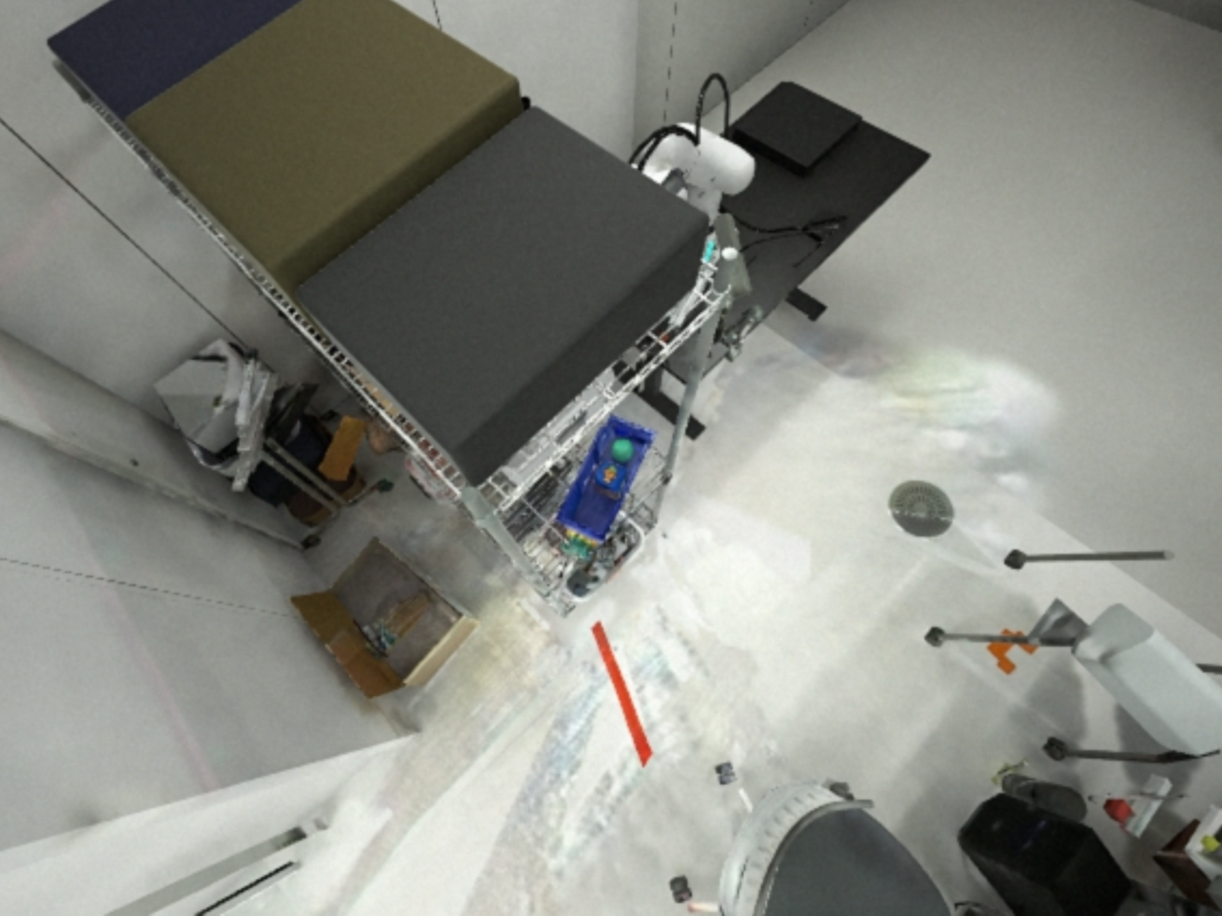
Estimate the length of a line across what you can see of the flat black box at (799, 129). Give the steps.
True span ≈ 30.7 cm
Edge pixels: (758, 106), (833, 148)
Apparent span = sqrt((833 - 758)^2 + (148 - 106)^2) = 86 px
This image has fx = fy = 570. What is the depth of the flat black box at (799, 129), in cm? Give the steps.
Depth = focal length * true span / apparent span = 570 * 30.7 / 86 = 203.5 cm
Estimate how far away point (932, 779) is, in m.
1.884
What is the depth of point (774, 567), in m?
2.189
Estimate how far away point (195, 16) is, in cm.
109.1
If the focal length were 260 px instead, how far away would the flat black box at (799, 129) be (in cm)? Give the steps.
Depth = focal length * true span / apparent span = 260 * 30.7 / 86 = 92.8 cm
